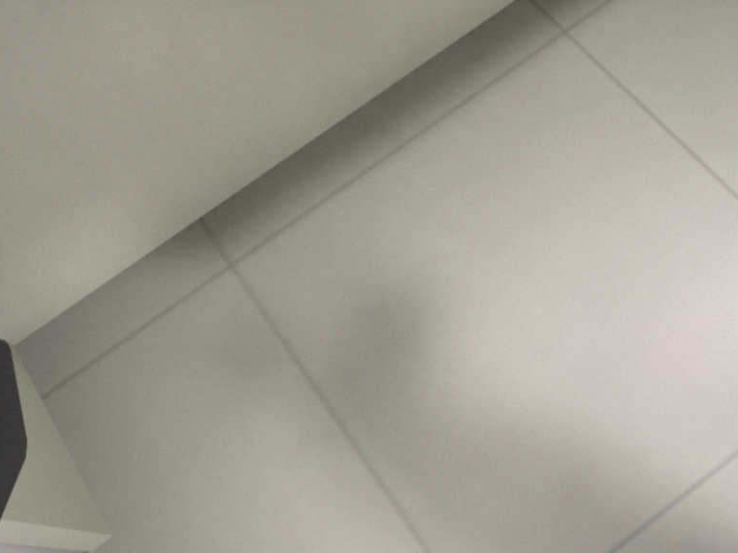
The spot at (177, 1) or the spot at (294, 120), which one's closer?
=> The spot at (177, 1)
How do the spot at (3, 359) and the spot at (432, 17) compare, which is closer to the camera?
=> The spot at (3, 359)
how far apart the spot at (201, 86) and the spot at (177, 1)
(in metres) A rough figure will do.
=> 0.14 m
